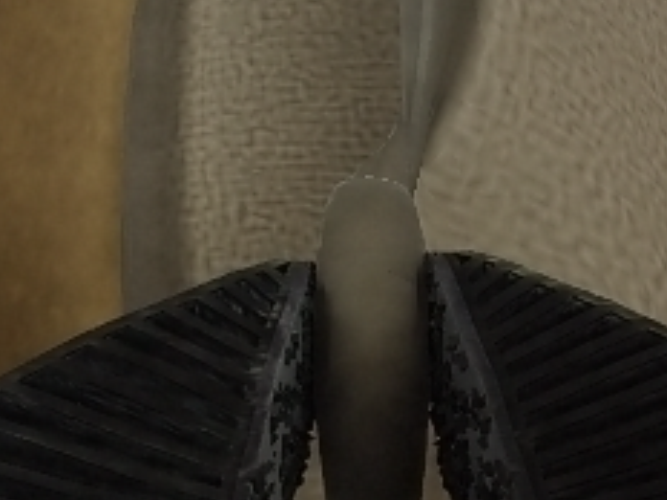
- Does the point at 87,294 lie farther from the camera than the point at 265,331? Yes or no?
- yes
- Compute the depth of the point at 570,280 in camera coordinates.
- 0.177 m
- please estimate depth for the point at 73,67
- 0.267 m
